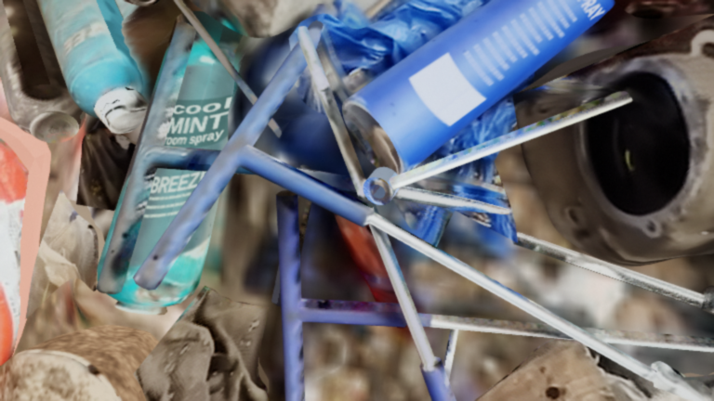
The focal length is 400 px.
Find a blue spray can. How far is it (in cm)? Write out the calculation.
Location: (472, 49)
Endpoints: (449, 27), (504, 96)
Apparent size = √((504 − 449)² + (96 − 27)²) = 88 px
Physical size ≈ 5.8 cm
Depth = focal length × physical size / apparent size = 400 × 5.8 / 88 = 26.4 cm
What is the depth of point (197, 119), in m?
0.274
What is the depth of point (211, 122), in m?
0.280
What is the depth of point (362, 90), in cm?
24.0
